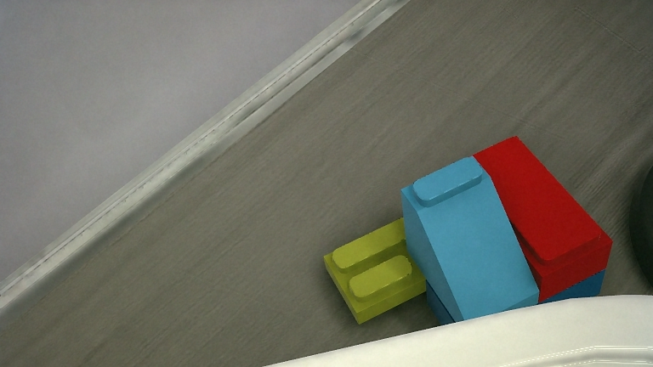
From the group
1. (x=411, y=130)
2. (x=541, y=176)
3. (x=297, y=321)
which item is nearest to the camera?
(x=541, y=176)

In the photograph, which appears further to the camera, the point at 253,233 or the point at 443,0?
the point at 443,0

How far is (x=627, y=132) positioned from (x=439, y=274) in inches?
5.50

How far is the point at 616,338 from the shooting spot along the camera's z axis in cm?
16.6

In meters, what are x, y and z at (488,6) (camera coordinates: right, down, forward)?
(0.089, -0.098, 0.431)

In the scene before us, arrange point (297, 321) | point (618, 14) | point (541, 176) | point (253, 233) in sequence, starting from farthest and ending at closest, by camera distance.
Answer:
1. point (618, 14)
2. point (253, 233)
3. point (297, 321)
4. point (541, 176)

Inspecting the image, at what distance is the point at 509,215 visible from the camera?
0.997ft

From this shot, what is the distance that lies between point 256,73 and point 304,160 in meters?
0.088

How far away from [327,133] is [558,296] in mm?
142

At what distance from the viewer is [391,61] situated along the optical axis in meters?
0.415

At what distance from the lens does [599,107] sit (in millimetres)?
384

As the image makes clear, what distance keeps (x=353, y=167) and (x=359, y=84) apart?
2.10 inches

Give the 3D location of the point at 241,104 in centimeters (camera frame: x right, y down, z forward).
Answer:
(-4.8, -4.5, 44.4)

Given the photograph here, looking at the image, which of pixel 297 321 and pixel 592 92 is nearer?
pixel 297 321

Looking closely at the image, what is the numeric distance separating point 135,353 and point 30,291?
8.6 cm

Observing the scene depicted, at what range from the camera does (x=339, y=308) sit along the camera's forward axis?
33.7 cm

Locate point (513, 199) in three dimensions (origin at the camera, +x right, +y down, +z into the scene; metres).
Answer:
(0.074, 0.006, 0.308)

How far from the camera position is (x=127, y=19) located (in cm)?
35.7

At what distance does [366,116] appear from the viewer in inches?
15.58

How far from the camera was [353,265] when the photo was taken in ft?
1.063

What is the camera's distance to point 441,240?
29.1cm

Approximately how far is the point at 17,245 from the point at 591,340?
304mm

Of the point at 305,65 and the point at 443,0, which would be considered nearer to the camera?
the point at 443,0
